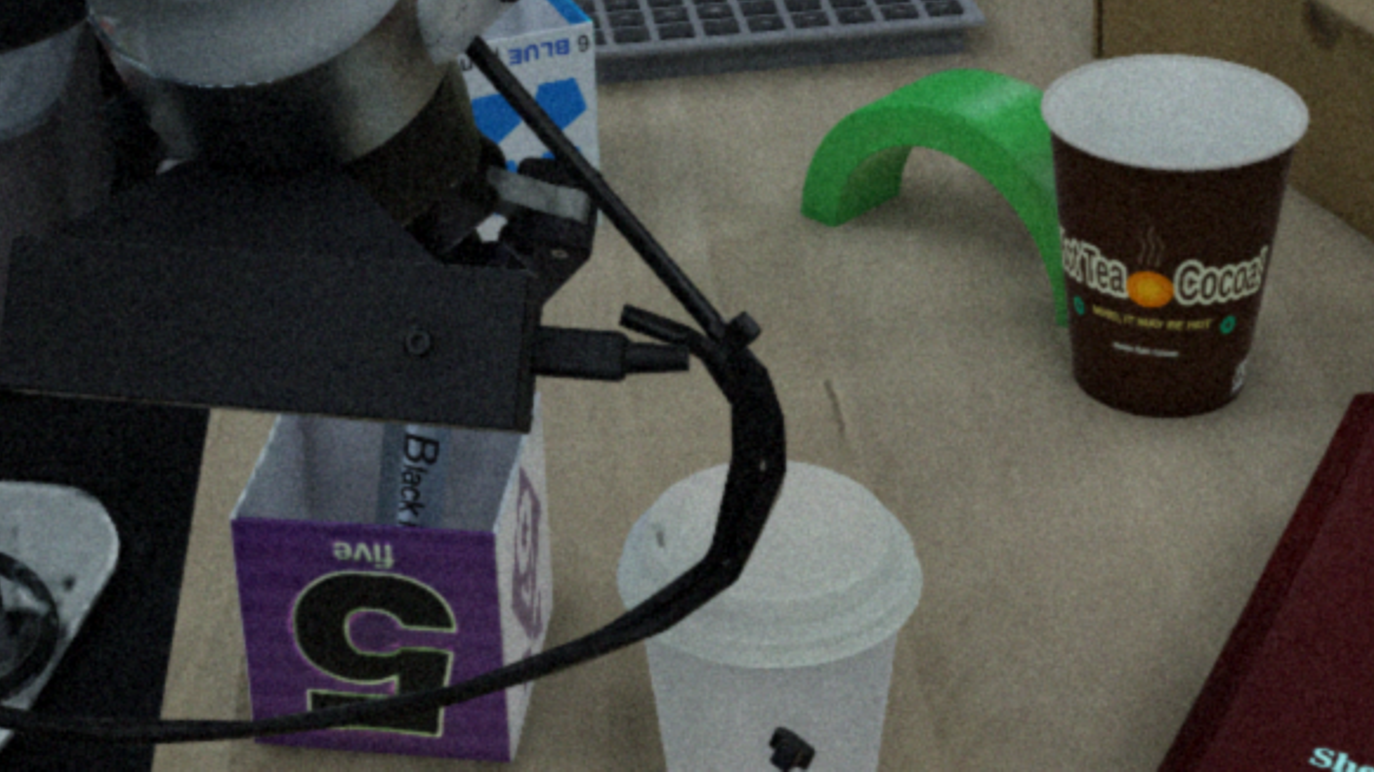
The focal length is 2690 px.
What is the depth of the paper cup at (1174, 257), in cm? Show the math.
Real size ≈ 13.1 cm
Edges: (1174, 54), (1174, 417)
Size in pixels = 417 − 54 = 363 px
Depth = focal length × real size ÷ size in pixels = 2690 × 13.1 ÷ 363 = 97.1 cm
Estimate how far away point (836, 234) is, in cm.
109.2
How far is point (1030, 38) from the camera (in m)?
1.251
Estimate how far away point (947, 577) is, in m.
0.878
